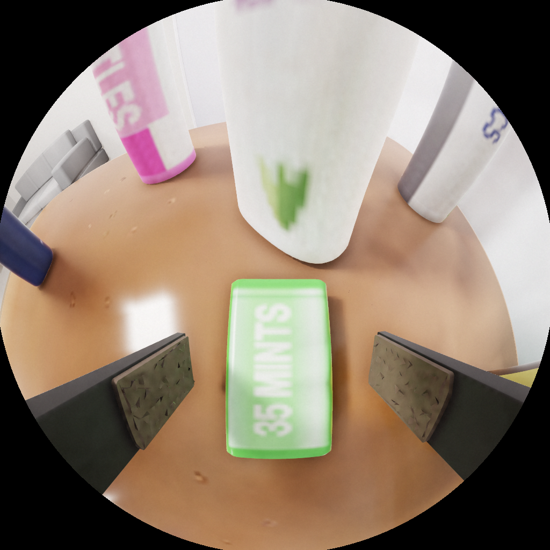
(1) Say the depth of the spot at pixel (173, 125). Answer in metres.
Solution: about 0.123 metres
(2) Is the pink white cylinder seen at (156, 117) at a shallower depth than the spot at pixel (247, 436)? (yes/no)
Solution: no
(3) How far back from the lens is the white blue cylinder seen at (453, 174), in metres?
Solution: about 0.092 metres
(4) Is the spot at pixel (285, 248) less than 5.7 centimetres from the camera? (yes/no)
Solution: no
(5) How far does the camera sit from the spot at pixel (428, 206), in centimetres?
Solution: about 13.1 centimetres
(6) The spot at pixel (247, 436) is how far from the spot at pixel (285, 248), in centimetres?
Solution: about 10.0 centimetres
